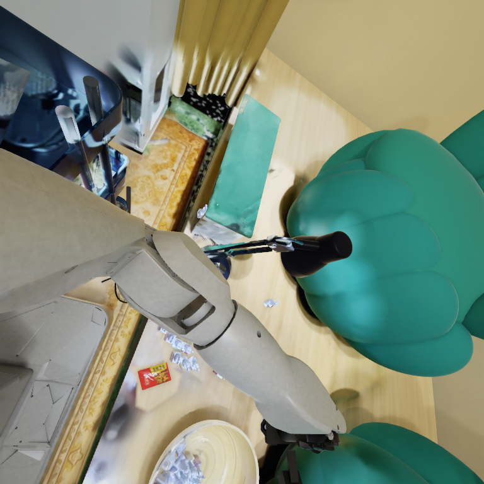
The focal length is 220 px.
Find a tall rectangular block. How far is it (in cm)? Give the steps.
Position in the image: (253, 126)
Opposite edges: (221, 164), (265, 181)
Span in pixels = √((265 − 221)² + (181 − 164)²) = 47 px
Actual span ≈ 14.8 cm
Distance = focal length × actual span ÷ span in pixels = 220 × 14.8 ÷ 47 = 69.3 cm
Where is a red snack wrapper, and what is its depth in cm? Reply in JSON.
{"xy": [164, 374], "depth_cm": 61.9}
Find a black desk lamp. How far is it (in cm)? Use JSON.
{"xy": [300, 247], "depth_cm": 38.3}
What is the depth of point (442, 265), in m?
0.557
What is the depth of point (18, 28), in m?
0.329
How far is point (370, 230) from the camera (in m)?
0.577
